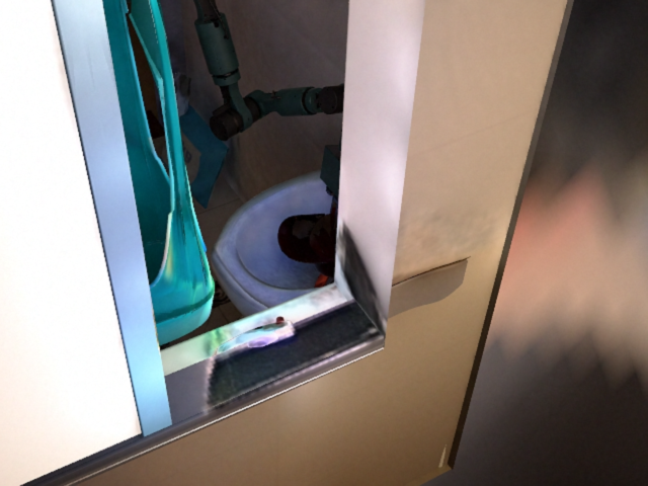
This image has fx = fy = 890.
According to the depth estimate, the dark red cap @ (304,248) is 1.8 m from the camera.
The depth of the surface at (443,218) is 1.6 m.
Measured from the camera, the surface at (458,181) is 1.5 m away.
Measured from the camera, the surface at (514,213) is 1.7 m away.
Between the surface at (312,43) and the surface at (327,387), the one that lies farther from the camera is the surface at (312,43).
